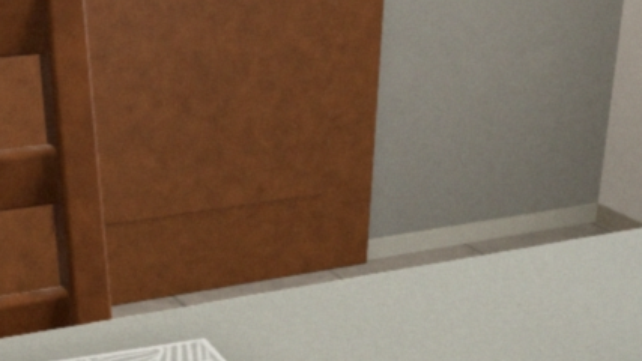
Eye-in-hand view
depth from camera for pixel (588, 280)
From the lens, pixel (588, 280) is about 35.2 in away.
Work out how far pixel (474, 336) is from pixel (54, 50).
Taking depth into account, pixel (474, 336) and pixel (54, 50) are 16.0 in apart.
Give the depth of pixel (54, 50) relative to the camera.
The depth at pixel (54, 50) is 40.2 in.
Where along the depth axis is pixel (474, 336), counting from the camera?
Pixel (474, 336) lies at roughly 31.6 in from the camera.
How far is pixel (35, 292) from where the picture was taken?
Seen from the camera, pixel (35, 292) lies at a depth of 41.3 in.
